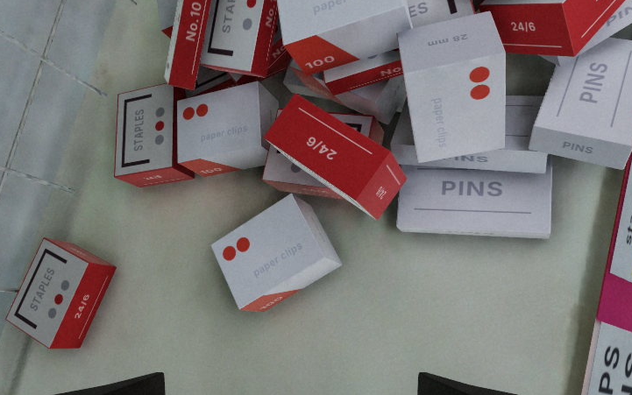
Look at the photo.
Question: For this image, is the red white box seen at (x=350, y=149) less than 40 centimetres away from the camera? (Y/N)
Answer: Y

Question: Under 12 centimetres from the camera, point (x=280, y=295)? (Y/N)
Answer: N

Question: How far is point (x=614, y=346) from me, looking through this camera? Don't use digits.
Answer: Twenty-three centimetres

Question: How far back from the lens is point (x=315, y=179)? Don't use digits.
Answer: Twenty-seven centimetres

Question: Say whether point (x=122, y=96) sits closer to the lens than point (x=424, y=74) does. (Y/N)
Answer: N

Question: Which has the lower depth value, point (x=491, y=25) or point (x=34, y=277)?
Answer: Point (x=491, y=25)

Question: What's the length of the vector from point (x=122, y=96) to the red white box seen at (x=350, y=149)? Don't use digits.
Answer: Seventeen centimetres

